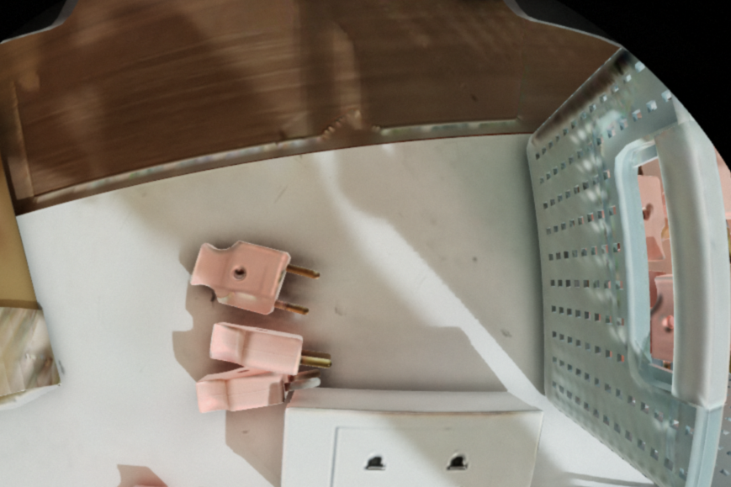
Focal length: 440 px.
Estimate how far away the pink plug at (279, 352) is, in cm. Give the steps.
Real size ~ 5.6 cm
Edges: (211, 340), (331, 361)
Apparent size = sqrt((331 - 211)**2 + (361 - 340)**2) = 122 px
Distance from the camera = focal length * real size / apparent size = 440 * 5.6 / 122 = 20.2 cm
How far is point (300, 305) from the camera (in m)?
0.219
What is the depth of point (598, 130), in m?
0.139
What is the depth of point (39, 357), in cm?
21.5
